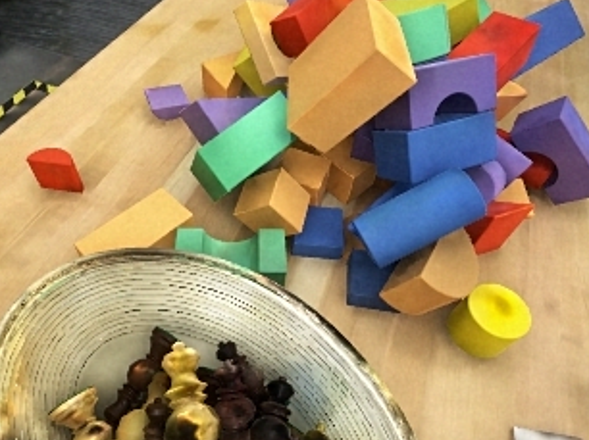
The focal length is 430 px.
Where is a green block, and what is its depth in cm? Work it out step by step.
Pixel: (210, 166)
Endpoints: (231, 125), (261, 165)
Apparent size = √((261 - 231)² + (165 - 125)²) = 50 px
Physical size ≈ 3.5 cm
Depth = focal length × physical size / apparent size = 430 × 3.5 / 50 = 30.1 cm
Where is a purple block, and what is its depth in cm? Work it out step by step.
Pixel: (551, 122)
Endpoints: (533, 107), (588, 197)
Apparent size = √((588 - 533)² + (197 - 107)²) = 105 px
Physical size ≈ 8.4 cm
Depth = focal length × physical size / apparent size = 430 × 8.4 / 105 = 34.4 cm
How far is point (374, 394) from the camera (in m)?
0.216
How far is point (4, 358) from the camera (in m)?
0.229
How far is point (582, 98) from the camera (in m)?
0.467
